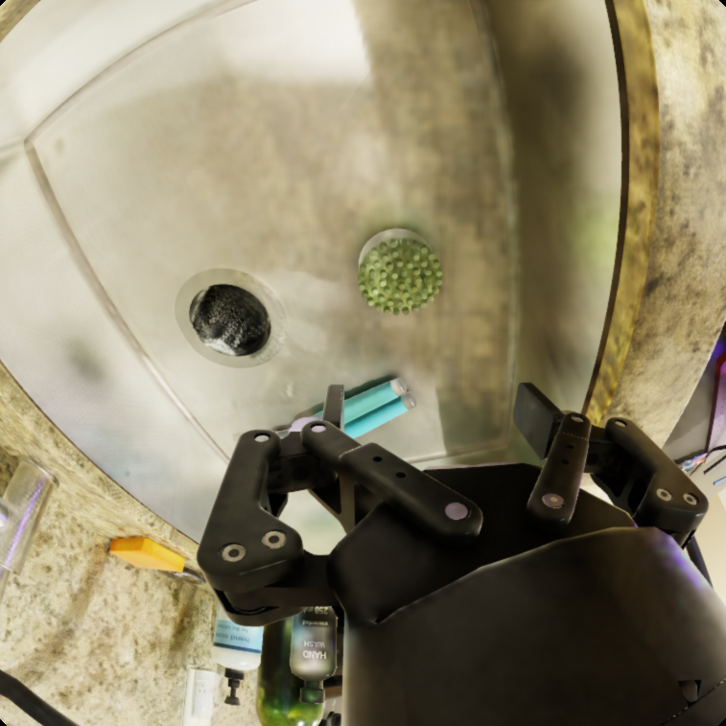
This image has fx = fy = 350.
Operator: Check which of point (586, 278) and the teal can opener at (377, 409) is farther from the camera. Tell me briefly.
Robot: That's the teal can opener at (377, 409).
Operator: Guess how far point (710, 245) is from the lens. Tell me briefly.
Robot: Roughly 0.099 m.
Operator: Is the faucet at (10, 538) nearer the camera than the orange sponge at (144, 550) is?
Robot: Yep.
